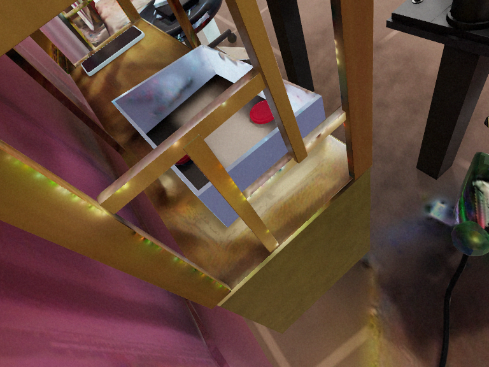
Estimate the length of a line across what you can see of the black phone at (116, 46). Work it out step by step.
Physical size: about 17.4 cm
Opposite edges: (84, 70), (140, 30)
Size in the image = sqrt((140 - 84)^2 + (70 - 30)^2) = 69 px
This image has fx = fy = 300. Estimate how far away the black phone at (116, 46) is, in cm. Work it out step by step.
Distance from the camera = focal length * physical size / size in the image = 300 * 17.4 / 69 = 75.7 cm
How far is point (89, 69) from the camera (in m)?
0.74
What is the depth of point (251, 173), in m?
0.35
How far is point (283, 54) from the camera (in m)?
0.86
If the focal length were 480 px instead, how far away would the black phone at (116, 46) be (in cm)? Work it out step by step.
Distance from the camera = focal length * physical size / size in the image = 480 * 17.4 / 69 = 121.0 cm
